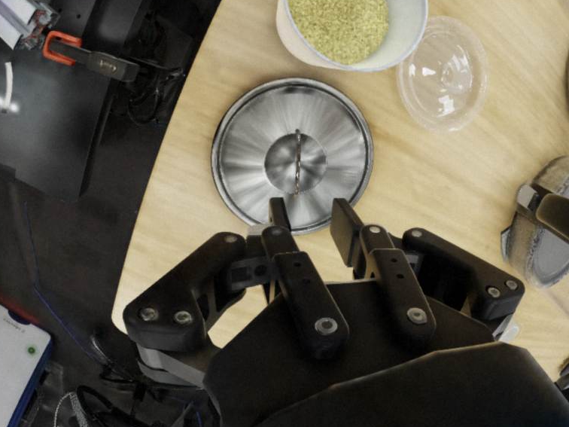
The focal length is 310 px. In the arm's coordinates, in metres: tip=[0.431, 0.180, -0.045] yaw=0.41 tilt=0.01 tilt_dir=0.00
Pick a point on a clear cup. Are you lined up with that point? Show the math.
Clear cup: at (567, 5)
Going straight down, the gripper lands at: (295, 184)
Gap right in the image ≈ 0.295 m
Gap up in the image ≈ 0.189 m
Image right, in the arm's axes = (cos(yaw), sin(yaw)) = (cos(0.41), sin(0.41)) = (0.917, 0.399)
Image up, in the arm's axes = (-sin(yaw), cos(yaw)) = (-0.399, 0.917)
Move = gap right × image right + gap up × image up = 0.295 × (0.917, 0.399) + 0.189 × (-0.399, 0.917) = (0.195, 0.291) m
Target = tip + move = (0.431, 0.180) + (0.195, 0.291) = (0.626, 0.471) m
Distance to move = √(0.195² + 0.291²) = 0.350 m
Lined up (within 0.02 m)? 0.350 ≥ 0.02, so no
